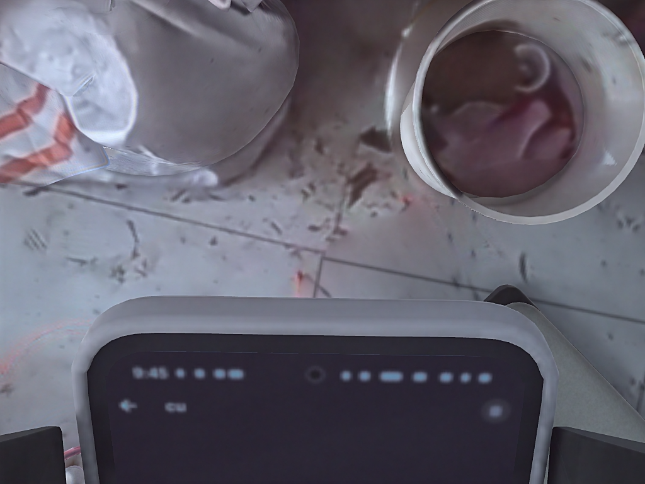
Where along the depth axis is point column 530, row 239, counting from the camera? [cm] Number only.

130.4

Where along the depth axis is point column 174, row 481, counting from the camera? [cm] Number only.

14.0

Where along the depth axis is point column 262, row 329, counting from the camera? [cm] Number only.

12.6

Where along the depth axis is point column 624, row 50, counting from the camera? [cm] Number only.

93.5

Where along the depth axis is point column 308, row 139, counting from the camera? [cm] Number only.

128.8

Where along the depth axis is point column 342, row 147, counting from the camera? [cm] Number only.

129.0

